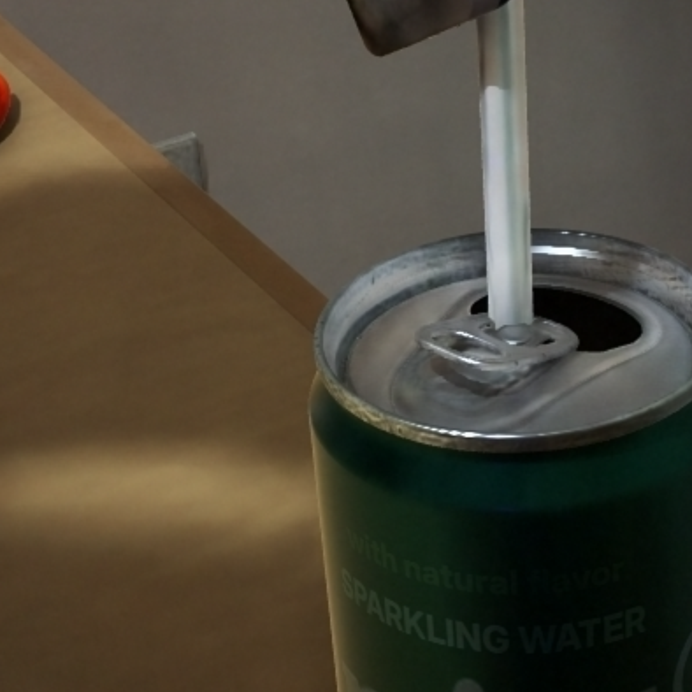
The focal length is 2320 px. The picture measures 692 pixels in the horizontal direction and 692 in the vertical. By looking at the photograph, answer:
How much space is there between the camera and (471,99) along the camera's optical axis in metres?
1.358

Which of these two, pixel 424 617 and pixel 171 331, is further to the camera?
pixel 171 331

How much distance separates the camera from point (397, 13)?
28.6 cm

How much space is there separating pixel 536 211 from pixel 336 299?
1114 millimetres

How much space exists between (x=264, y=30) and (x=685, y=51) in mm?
292

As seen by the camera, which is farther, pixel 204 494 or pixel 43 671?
pixel 204 494

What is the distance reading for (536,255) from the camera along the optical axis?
0.324 meters

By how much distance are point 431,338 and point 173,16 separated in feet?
3.179

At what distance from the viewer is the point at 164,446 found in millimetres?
481

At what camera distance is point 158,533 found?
45.4cm

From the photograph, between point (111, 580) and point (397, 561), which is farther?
point (111, 580)

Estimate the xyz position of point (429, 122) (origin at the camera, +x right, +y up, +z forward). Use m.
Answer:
(0.049, 0.130, 1.350)

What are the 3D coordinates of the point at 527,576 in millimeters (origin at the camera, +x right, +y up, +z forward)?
(23, -29, 287)

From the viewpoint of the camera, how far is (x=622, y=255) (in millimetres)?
319

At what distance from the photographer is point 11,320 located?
20.96 inches

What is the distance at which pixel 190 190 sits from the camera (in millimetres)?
582

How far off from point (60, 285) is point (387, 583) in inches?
10.34
